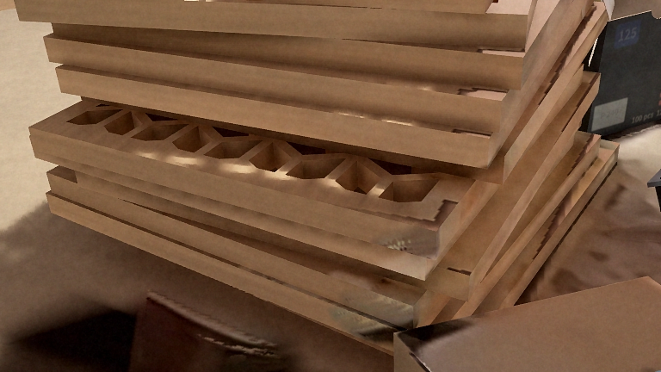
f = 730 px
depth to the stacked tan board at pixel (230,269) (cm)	44.3
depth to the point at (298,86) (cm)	39.2
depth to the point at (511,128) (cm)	38.8
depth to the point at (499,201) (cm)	42.4
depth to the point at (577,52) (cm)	49.3
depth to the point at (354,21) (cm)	37.3
